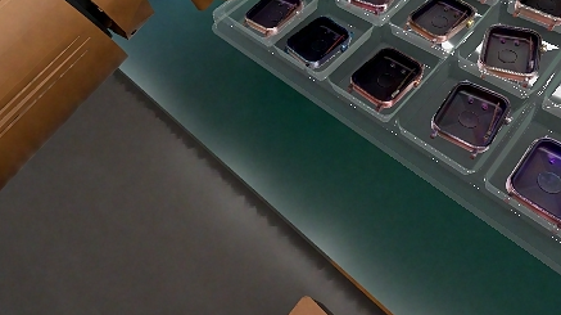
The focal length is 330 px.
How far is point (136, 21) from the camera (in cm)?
16.2
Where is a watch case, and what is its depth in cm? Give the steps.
Location: (473, 129)
Endpoints: (441, 103), (497, 132)
Size in pixels = sqrt((497 - 441)^2 + (132 - 103)^2) = 63 px
Real size ≈ 3.7 cm
Depth = focal length * real size / size in pixels = 330 * 3.7 / 63 = 19.4 cm
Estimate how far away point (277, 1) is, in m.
0.29
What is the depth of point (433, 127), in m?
0.20
